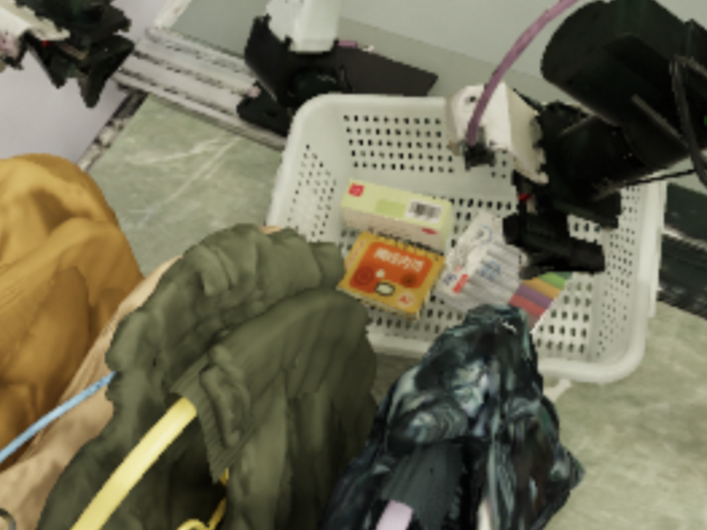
So how far away from us is the surface at <68, 480> in this picture?
A. 71cm
B. 111cm
C. 45cm
D. 29cm
C. 45cm
Less than 28cm from the camera: is that where the surface at <283, 437> is?
A. No
B. Yes
A. No
Tell me the distance from the camera to the surface at <337, 160>.
A. 202cm
B. 101cm
C. 404cm
D. 809cm
B. 101cm
Estimate how far from the lens the surface at <522, 108> is.
A. 307cm
B. 146cm
C. 33cm
D. 70cm
D. 70cm
What's the depth to the surface at <692, 205>?
A. 97cm
B. 208cm
C. 45cm
D. 21cm
A. 97cm
